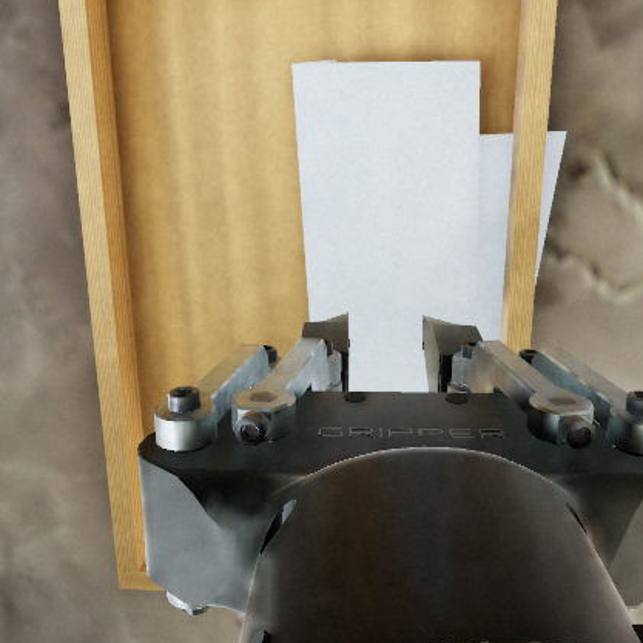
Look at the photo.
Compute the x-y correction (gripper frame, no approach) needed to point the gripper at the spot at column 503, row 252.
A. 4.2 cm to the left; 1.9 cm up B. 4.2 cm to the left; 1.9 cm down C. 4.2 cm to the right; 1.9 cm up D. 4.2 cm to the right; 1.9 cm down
C
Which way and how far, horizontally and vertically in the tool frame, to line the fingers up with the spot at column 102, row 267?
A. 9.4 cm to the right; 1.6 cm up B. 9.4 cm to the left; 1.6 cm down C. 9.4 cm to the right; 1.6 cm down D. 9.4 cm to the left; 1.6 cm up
D
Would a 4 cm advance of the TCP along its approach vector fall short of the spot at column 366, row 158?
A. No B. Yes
A
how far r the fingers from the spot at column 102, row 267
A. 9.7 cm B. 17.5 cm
A
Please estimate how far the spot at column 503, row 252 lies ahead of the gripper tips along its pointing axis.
1.9 cm.
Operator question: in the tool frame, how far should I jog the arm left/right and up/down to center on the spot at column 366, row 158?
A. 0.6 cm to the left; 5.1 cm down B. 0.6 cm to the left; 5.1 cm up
B
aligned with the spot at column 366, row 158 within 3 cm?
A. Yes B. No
B
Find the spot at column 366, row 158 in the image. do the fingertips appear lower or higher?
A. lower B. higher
A
